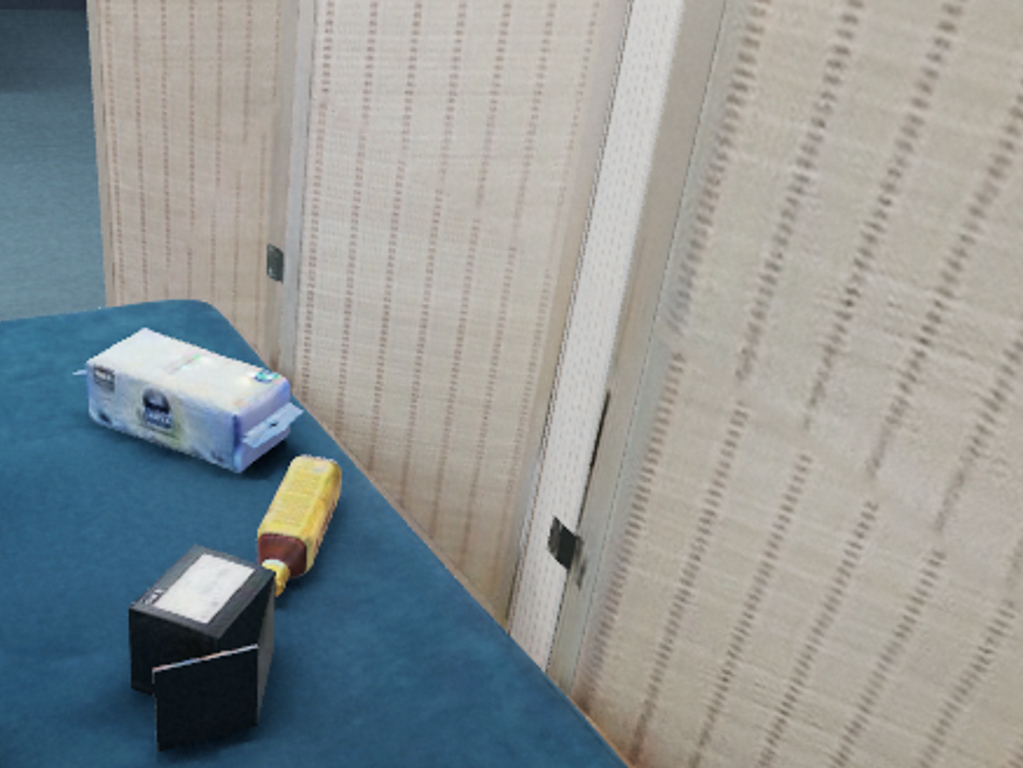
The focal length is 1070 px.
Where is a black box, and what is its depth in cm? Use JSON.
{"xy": [190, 675], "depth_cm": 87.6}
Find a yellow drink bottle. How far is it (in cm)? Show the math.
Position in the image: (319, 490)
Edge pixels: (271, 503), (327, 525)
Size in the image = √((327 - 271)² + (525 - 503)²) = 60 px
Real size ≈ 6.5 cm
Distance from the camera = focal length · real size / size in the image = 1070 · 6.5 / 60 = 115.9 cm
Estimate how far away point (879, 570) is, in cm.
93.6
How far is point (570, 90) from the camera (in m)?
1.245
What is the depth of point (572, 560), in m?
1.045
